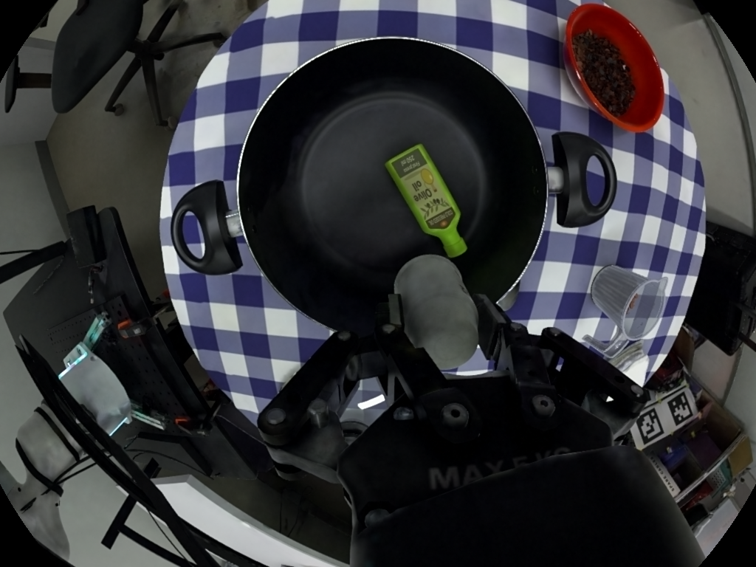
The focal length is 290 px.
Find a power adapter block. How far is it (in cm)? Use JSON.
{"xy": [80, 217], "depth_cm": 28.0}
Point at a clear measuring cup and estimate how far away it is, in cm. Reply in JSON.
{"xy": [609, 284], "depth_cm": 29.4}
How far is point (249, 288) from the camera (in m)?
0.35
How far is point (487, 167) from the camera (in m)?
0.28
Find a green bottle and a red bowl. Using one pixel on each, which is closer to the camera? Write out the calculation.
Green bottle: at (404, 170), depth ≈ 26.6 cm
Red bowl: at (634, 116), depth ≈ 22.4 cm
Compare the depths: 22.4 < 26.6
Answer: red bowl
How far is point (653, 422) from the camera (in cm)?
101.0
